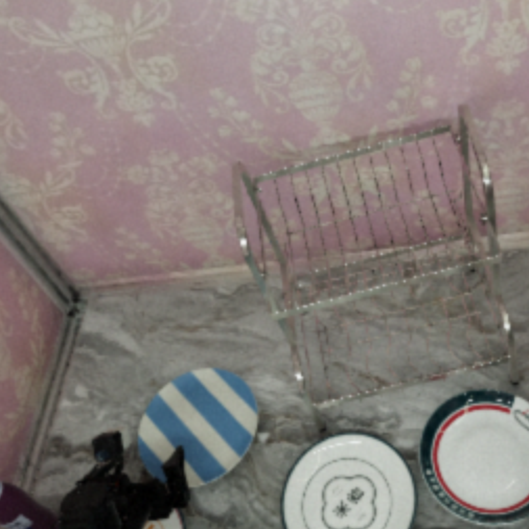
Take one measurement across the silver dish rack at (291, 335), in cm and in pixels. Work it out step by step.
True size ~ 32.1 cm
Edge pixels: (265, 299), (497, 242)
Apparent size = sqrt((497 - 265)**2 + (299 - 242)**2) = 239 px
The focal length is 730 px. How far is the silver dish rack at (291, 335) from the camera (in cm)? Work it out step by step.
Depth = focal length * true size / apparent size = 730 * 32.1 / 239 = 98.0 cm
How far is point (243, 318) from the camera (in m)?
1.32
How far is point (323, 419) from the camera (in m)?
1.14
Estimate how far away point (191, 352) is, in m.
1.29
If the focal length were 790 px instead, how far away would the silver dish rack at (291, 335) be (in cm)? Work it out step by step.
Depth = focal length * true size / apparent size = 790 * 32.1 / 239 = 106.1 cm
